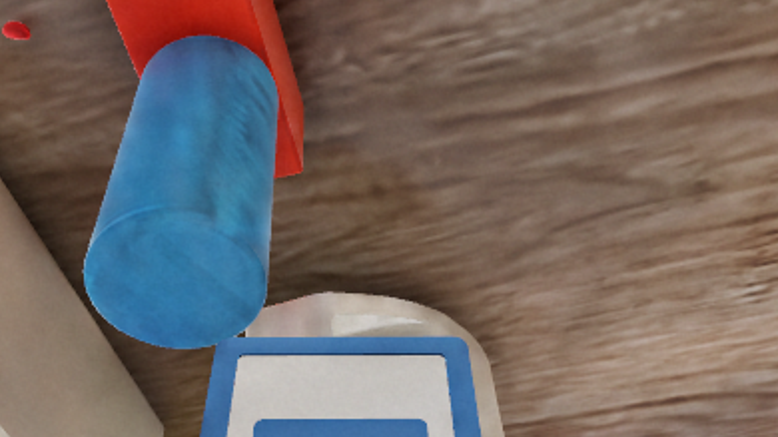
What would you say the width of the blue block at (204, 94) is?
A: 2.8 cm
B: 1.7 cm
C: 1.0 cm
A
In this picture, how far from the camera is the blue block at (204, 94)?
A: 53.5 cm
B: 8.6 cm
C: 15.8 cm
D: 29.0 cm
C
